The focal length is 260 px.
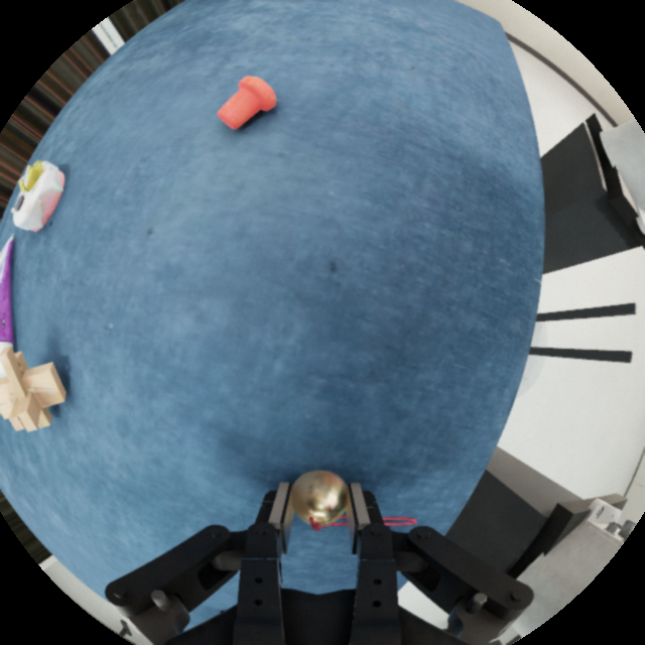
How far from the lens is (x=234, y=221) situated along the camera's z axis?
0.431ft

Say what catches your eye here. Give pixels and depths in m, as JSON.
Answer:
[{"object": "wooden cross shaped puzzle", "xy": [42, 389], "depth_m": 0.102}, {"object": "golden bell", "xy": [331, 498], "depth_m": 0.106}, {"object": "small stopper shaped toy", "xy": [256, 91], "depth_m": 0.109}]

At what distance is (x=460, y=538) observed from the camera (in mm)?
210

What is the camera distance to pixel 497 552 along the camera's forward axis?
14.6 cm

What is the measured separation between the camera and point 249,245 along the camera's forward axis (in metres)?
0.131

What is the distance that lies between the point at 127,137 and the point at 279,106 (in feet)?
0.455

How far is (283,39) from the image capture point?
0.141 m

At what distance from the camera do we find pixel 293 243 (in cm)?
13.1

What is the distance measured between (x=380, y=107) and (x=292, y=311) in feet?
0.520

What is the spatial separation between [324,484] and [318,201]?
0.150m

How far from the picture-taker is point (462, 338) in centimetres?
12.9

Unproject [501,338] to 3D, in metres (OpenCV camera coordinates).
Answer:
(0.107, 0.009, 0.129)

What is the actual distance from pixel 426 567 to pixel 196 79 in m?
0.367

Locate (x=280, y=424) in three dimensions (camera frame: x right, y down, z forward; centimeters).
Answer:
(-2.2, 5.4, 12.7)

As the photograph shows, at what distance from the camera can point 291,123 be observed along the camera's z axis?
0.134 meters
